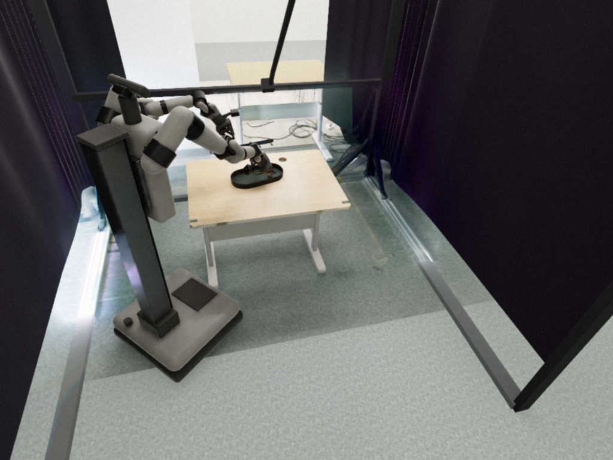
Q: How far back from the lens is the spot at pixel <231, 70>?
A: 3.29 m
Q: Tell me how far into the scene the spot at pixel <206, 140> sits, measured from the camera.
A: 1.43 m
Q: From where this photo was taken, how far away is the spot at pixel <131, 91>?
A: 1.29 m
